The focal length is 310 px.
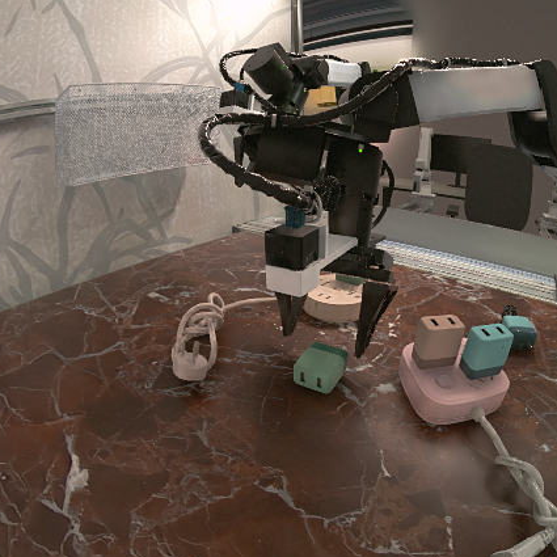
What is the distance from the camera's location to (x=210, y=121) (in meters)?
0.223

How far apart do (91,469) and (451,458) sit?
0.953 ft

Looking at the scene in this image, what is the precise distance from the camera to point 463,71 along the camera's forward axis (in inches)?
8.99

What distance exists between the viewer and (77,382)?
0.284 meters

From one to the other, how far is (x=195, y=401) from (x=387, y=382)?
19.0 cm

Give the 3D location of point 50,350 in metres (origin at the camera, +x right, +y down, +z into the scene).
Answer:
(-0.305, 0.100, 0.330)

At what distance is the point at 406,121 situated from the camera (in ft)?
0.809

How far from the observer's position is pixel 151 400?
272 millimetres

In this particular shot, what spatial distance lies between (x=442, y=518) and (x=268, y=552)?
0.389ft

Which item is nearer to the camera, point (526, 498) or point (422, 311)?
point (526, 498)

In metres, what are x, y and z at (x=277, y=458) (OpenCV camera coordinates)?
(-0.002, 0.142, 0.216)

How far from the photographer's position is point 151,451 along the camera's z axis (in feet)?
0.708

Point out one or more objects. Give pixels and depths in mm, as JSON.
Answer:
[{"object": "blue plug", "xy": [488, 344], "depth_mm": 216}, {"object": "beige power cord", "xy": [194, 370], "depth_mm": 279}, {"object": "pink square power strip", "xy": [441, 404], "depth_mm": 216}, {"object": "green plug", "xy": [307, 371], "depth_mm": 281}, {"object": "knotted white cord", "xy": [537, 489], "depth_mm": 123}, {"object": "white mesh basket", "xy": [60, 108], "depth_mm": 397}]

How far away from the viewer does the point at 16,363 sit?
294mm

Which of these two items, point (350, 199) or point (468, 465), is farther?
point (350, 199)

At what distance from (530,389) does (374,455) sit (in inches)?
7.65

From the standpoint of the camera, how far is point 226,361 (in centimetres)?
33.4

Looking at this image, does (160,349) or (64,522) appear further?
(160,349)
